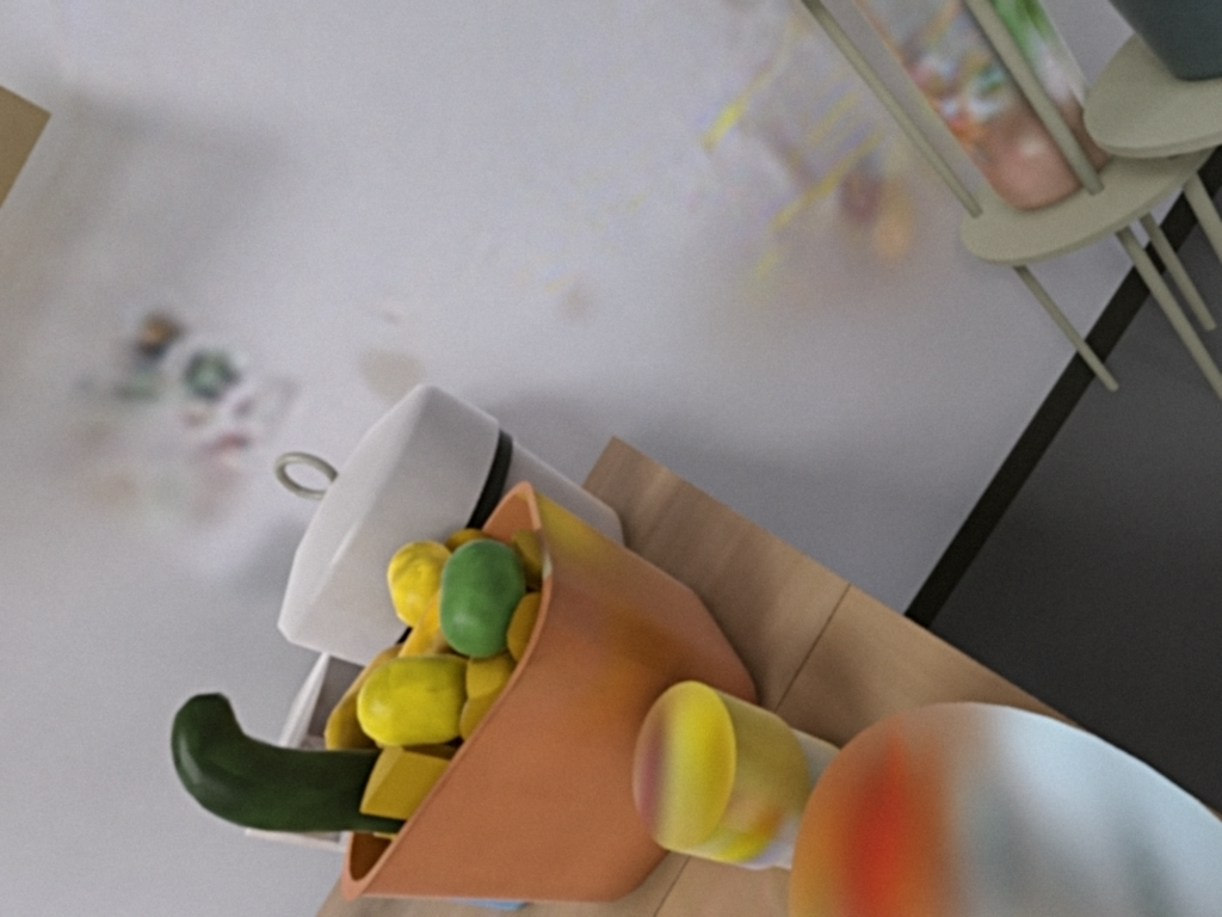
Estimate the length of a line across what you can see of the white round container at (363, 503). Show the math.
Real size ~ 22.9 cm
Opposite edges: (287, 638), (432, 384)
Size in pixels = sqrt((432 - 287)**2 + (638 - 384)**2) = 292 px
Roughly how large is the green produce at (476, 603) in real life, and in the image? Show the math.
Real size ~ 5.2 cm
Opposite edges: (460, 651), (498, 542)
Size in pixels = sqrt((498 - 460)**2 + (651 - 542)**2) = 115 px
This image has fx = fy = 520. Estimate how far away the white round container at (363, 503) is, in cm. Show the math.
Depth = focal length * real size / size in pixels = 520 * 22.9 / 292 = 40.8 cm
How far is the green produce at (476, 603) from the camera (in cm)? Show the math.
Depth = focal length * real size / size in pixels = 520 * 5.2 / 115 = 23.5 cm
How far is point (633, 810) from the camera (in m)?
0.282
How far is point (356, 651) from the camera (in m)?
0.411
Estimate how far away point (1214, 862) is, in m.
0.099
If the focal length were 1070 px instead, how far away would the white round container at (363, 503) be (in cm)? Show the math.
Depth = focal length * real size / size in pixels = 1070 * 22.9 / 292 = 83.9 cm
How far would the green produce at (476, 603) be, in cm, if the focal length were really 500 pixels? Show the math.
Depth = focal length * real size / size in pixels = 500 * 5.2 / 115 = 22.6 cm
